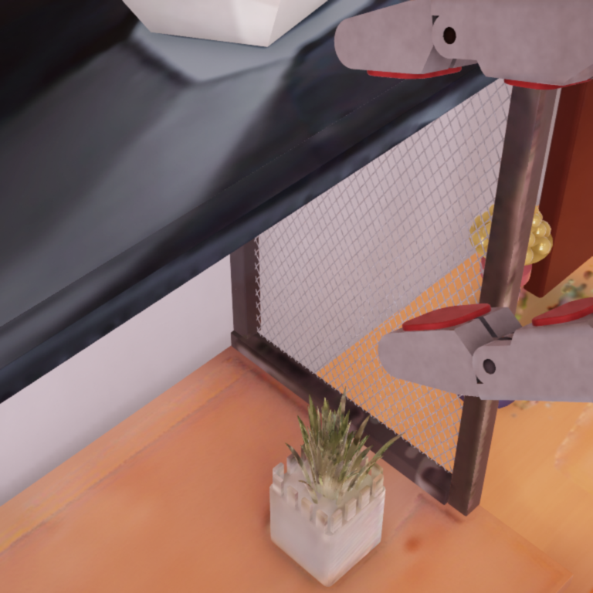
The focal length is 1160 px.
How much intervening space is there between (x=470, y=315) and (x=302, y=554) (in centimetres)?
54.3

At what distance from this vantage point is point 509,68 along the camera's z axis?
389 millimetres

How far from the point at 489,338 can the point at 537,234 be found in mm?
715

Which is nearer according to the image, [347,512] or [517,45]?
[517,45]

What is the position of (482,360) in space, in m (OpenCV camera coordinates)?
(0.069, 0.024, 0.431)

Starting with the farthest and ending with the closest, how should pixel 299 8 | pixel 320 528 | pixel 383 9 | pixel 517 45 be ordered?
pixel 320 528, pixel 299 8, pixel 383 9, pixel 517 45

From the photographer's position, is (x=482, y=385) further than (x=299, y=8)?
No

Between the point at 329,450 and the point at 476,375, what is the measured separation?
45.0cm

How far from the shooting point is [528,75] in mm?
384

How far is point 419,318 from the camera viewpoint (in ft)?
1.539

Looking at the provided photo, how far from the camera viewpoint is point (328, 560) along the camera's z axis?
3.025 feet

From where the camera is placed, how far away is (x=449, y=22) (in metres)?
0.403

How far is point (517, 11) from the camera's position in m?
0.381

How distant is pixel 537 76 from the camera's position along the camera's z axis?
1.254 feet

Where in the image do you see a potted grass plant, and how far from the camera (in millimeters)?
[340,526], 904 millimeters

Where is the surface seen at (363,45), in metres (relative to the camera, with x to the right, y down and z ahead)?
(0.025, -0.095, 0.437)

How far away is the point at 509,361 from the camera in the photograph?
422mm

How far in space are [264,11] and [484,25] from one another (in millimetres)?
272
